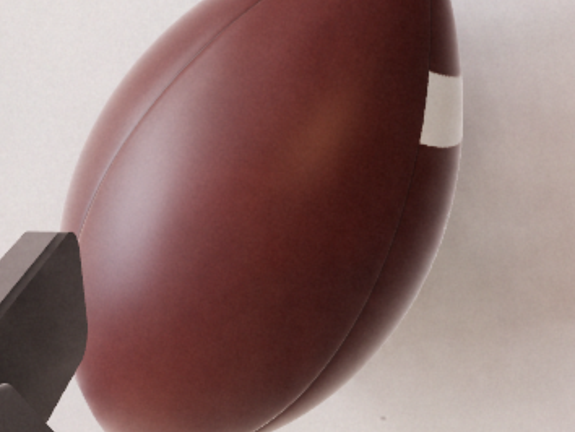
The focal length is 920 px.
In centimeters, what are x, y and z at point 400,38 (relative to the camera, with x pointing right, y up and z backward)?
(3.9, 6.1, -31.4)

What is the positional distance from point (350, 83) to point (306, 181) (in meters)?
0.036

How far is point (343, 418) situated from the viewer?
1.615 ft

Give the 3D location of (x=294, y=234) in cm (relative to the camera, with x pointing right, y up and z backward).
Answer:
(0.3, -0.6, -30.9)

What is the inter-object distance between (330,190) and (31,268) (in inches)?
7.31

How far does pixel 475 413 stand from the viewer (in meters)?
0.472

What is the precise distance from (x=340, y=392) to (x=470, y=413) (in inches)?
2.74

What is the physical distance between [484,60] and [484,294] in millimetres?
116

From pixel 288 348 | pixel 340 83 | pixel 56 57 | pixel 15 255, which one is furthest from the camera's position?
pixel 56 57

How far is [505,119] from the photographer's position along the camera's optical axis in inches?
16.56

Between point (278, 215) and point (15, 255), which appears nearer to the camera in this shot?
point (15, 255)

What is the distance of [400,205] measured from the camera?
0.321m

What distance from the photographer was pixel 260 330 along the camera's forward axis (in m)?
0.323

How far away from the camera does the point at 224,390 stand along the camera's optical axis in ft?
1.115

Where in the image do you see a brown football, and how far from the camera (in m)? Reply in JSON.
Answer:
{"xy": [223, 247], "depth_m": 0.311}

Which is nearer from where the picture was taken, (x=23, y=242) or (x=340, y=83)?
(x=23, y=242)

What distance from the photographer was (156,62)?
334 mm

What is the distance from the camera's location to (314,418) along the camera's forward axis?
497mm
